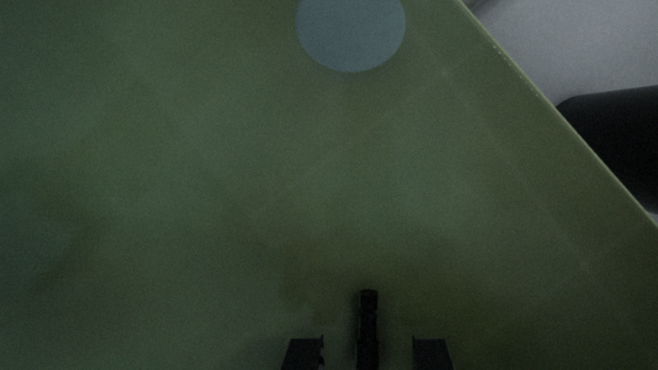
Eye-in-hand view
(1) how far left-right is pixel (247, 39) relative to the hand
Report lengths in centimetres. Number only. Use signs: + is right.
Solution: -3.7
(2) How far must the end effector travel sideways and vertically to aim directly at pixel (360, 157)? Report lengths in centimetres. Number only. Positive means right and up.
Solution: (-0.2, 5.1)
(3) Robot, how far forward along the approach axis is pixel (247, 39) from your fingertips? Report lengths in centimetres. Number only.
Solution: 3.0
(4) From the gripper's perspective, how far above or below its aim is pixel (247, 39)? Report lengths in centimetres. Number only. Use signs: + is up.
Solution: 8.7
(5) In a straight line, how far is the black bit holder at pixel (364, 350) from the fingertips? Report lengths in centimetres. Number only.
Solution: 1.2
